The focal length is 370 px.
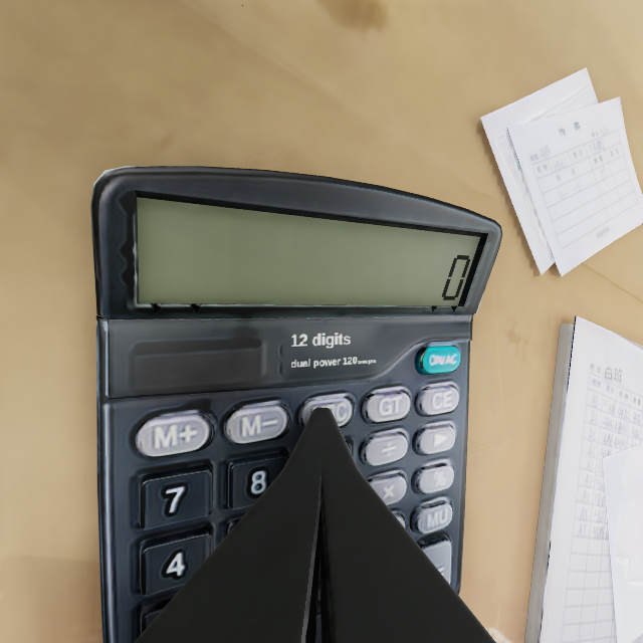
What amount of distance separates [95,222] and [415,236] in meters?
0.084

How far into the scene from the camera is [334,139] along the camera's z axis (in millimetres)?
145

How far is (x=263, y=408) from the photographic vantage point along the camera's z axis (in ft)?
0.339

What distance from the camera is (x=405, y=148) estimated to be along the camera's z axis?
160 mm

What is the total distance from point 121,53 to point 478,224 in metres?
0.123

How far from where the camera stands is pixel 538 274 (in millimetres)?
191

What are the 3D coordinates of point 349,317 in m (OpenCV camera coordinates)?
(0.008, -0.001, 0.114)

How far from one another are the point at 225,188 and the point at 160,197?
0.014 meters

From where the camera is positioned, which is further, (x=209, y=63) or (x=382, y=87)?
(x=382, y=87)

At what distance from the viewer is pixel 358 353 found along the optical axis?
11.6 cm

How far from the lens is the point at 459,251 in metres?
0.123

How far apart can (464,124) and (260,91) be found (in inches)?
3.91

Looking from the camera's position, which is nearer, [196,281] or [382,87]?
[196,281]

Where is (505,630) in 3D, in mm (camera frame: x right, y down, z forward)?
(83, 140, 168)

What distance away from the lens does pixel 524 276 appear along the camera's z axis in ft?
0.614

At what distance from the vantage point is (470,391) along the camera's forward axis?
167 millimetres

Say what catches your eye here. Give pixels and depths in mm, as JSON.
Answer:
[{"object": "paper slip", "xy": [560, 93], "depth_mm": 206}, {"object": "small white printed slip", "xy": [583, 157], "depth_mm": 210}]

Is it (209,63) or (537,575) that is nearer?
(209,63)
